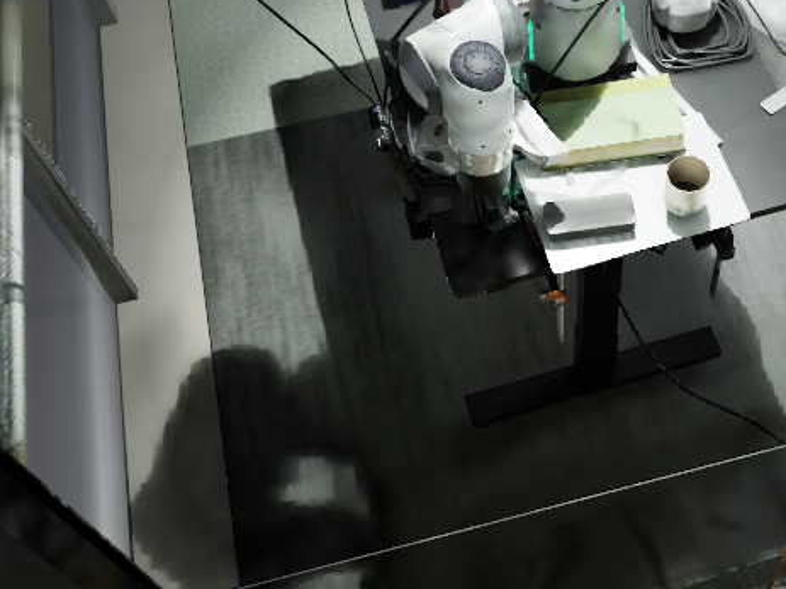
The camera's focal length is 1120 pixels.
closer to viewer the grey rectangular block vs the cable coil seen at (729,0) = grey rectangular block
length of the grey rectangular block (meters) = 0.13
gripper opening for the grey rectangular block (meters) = 0.06
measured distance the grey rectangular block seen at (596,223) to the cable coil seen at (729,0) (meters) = 0.56
